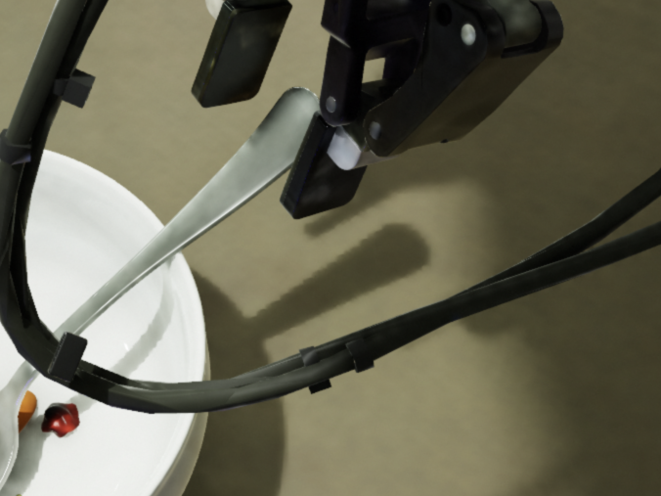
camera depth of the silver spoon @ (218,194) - 60.0 cm
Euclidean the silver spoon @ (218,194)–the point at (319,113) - 6.1 cm
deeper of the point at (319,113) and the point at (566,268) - The point at (319,113)
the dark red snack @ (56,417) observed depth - 63.1 cm
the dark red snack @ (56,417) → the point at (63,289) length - 4.6 cm
